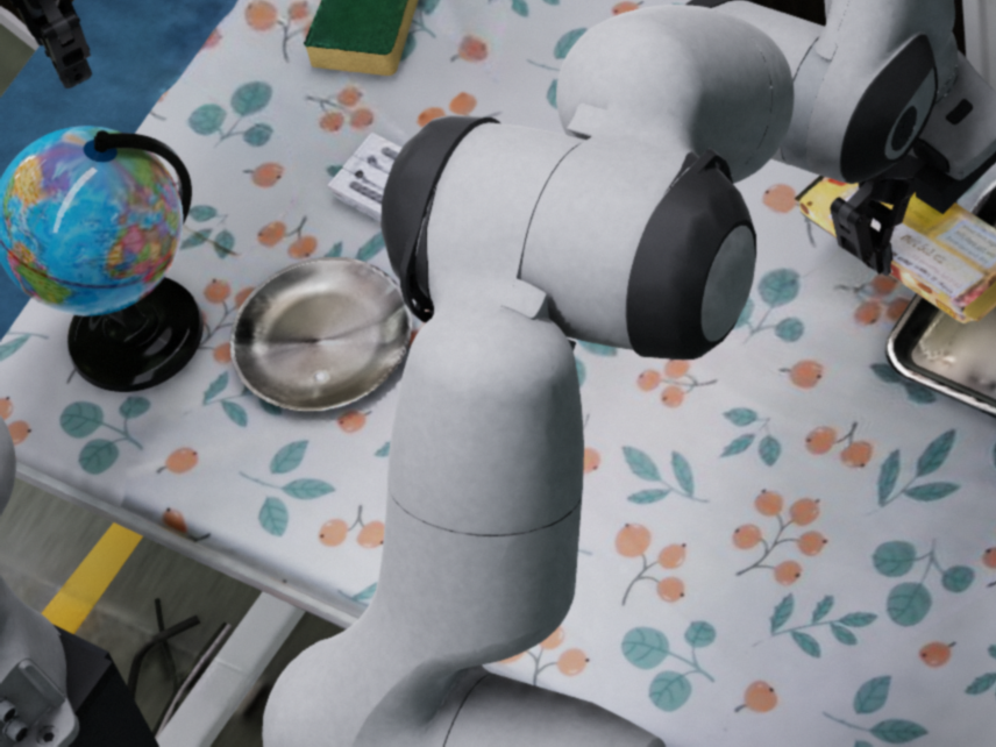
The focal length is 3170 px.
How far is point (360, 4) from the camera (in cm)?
262.5
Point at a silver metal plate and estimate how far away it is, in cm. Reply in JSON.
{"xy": [339, 308], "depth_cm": 248.8}
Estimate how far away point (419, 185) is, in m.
1.770
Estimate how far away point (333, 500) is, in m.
2.392
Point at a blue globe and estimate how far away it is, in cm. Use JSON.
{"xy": [80, 183], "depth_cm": 231.5}
